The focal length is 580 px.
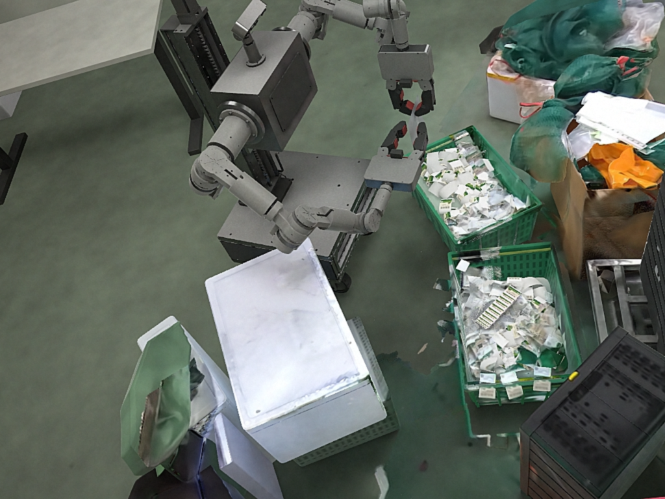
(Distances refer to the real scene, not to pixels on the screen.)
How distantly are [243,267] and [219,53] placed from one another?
2.397 ft

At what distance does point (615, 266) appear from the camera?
2139 mm

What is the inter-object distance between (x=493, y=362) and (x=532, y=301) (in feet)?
0.913

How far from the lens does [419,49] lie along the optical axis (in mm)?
1900

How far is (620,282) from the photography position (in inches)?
82.59

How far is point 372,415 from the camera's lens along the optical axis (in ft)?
5.948

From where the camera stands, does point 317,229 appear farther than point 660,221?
Yes

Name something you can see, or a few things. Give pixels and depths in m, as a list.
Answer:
- orange plastic bag (627, 169): 1.952 m
- white sheets (641, 125): 2.024 m
- white foam box (280, 305): 1.852 m
- foam lid (247, 471): 1.788 m

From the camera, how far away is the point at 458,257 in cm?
227.2

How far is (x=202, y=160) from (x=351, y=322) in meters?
0.820

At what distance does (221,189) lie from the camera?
5.782 feet

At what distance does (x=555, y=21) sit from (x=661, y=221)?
126.9 centimetres

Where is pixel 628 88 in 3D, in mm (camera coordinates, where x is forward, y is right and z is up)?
(2181, 1113, 606)

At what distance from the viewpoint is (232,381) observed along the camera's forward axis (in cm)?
172.3

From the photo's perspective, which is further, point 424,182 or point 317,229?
point 424,182

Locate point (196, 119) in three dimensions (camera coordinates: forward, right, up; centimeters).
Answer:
(356.6, -83.5, 79.9)

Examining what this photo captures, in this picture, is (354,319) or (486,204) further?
(486,204)

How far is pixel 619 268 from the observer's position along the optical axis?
6.992ft
